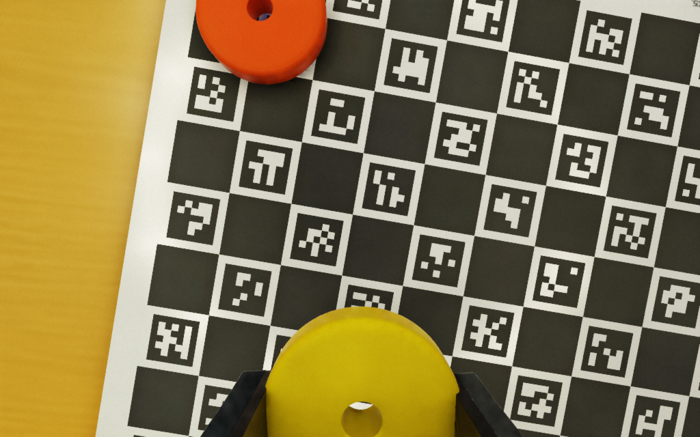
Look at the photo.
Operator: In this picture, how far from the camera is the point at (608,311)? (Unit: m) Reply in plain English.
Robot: In camera coordinates, the point at (608,311) has a depth of 0.107 m.
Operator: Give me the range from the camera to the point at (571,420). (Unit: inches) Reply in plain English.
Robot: Looking through the camera, the point at (571,420) is about 4.2 in away.
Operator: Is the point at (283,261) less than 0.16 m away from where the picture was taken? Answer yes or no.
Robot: Yes
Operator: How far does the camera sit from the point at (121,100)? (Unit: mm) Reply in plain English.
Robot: The point at (121,100) has a depth from the camera of 115 mm.
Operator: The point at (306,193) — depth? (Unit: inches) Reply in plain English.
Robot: The depth of the point at (306,193) is 4.1 in.
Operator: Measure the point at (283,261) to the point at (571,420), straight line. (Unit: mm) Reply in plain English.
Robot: The distance separating the point at (283,261) and the point at (571,420) is roughly 108 mm.
